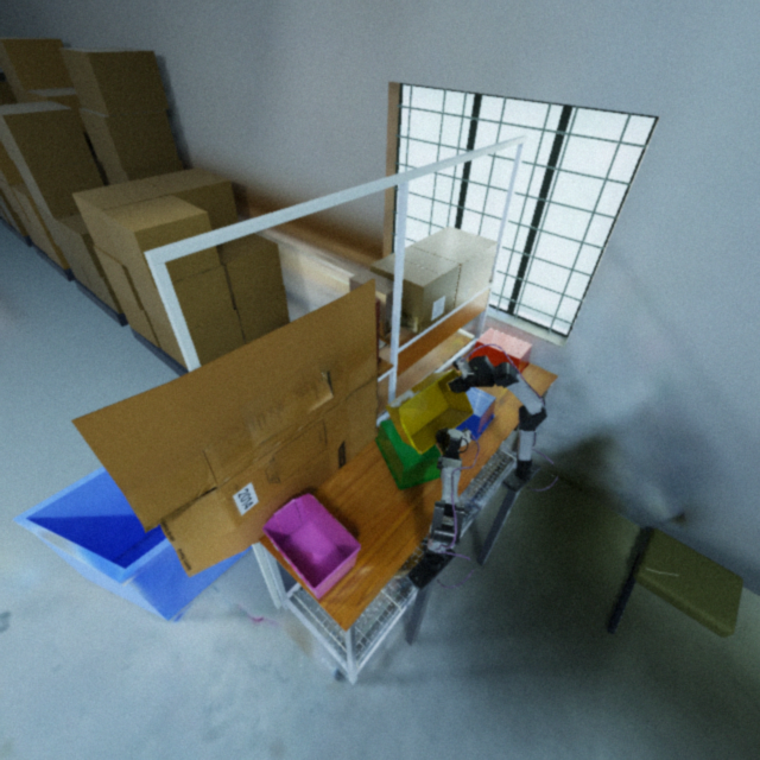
the pink plastic bin @ column 299, row 525 long side - 1.1 feet
true width of the pink plastic bin @ column 299, row 525 - 0.7 feet
the flattened cardboard sheet @ column 201, row 483 depth - 4.1 feet
depth to the pink plastic bin @ column 299, row 525 - 5.4 feet
